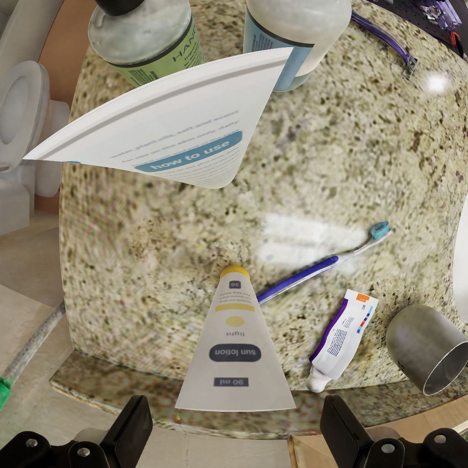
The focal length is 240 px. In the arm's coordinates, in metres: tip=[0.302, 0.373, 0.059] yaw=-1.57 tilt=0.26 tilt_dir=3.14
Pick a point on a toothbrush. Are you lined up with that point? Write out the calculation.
Toothbrush: pixel (265, 296)
Spot straight below the gripper: (235, 280)
Error right in the picture ≈ 0.031 m
Error up in the picture ≈ -0.016 m
Picture right, in the arm's axes = (cos(yaw), sin(yaw)) = (cos(-1.57), sin(-1.57)) = (0.001, -1.000)
Picture up, in the arm's axes = (-sin(yaw), cos(yaw)) = (1.000, 0.001)
Move = error right × picture right + error up × picture up = 0.031 × (0.001, -1.000) + (-0.016) × (1.000, 0.001) = (-0.016, -0.031) m
Target = tip + move = (0.302, 0.373) + (-0.016, -0.031) = (0.286, 0.342) m
Length of the move = √((-0.016)² + (-0.031)²) = 0.035 m
Lined up (within 0.02 m)? 0.035 ≥ 0.02, so no
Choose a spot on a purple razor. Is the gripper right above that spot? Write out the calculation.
Purple razor: pixel (380, 32)
Spot straight below the gripper: (235, 280)
Error right in the picture ≈ 0.165 m
Error up in the picture ≈ 0.288 m
Picture right, in the arm's axes = (cos(yaw), sin(yaw)) = (cos(-1.57), sin(-1.57)) = (0.001, -1.000)
Picture up, in the arm's axes = (-sin(yaw), cos(yaw)) = (1.000, 0.001)
Move = error right × picture right + error up × picture up = 0.165 × (0.001, -1.000) + 0.288 × (1.000, 0.001) = (0.288, -0.165) m
Target = tip + move = (0.302, 0.373) + (0.288, -0.165) = (0.590, 0.208) m
Length of the move = √(0.288² + (-0.165)²) = 0.332 m
Lined up (within 0.02 m)? 0.332 ≥ 0.02, so no
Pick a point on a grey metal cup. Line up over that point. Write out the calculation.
Grey metal cup: pixel (422, 353)
Spot straight below the gripper: (235, 280)
Error right in the picture ≈ 0.200 m
Error up in the picture ≈ -0.062 m
Picture right, in the arm's axes = (cos(yaw), sin(yaw)) = (cos(-1.57), sin(-1.57)) = (0.001, -1.000)
Picture up, in the arm's axes = (-sin(yaw), cos(yaw)) = (1.000, 0.001)
Move = error right × picture right + error up × picture up = 0.200 × (0.001, -1.000) + (-0.062) × (1.000, 0.001) = (-0.062, -0.200) m
Target = tip + move = (0.302, 0.373) + (-0.062, -0.200) = (0.240, 0.173) m
Length of the move = √((-0.062)² + (-0.200)²) = 0.209 m
Lined up already (within 0.02 m)? 0.209 ≥ 0.02, so no
